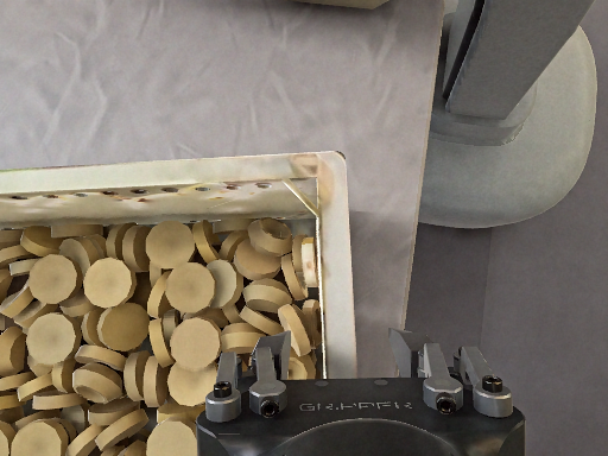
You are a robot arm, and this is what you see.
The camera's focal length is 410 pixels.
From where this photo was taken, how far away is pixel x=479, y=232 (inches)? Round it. Approx. 43 inches
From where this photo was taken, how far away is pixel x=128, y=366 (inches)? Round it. Approx. 12 inches
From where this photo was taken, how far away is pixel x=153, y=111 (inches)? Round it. Approx. 15 inches
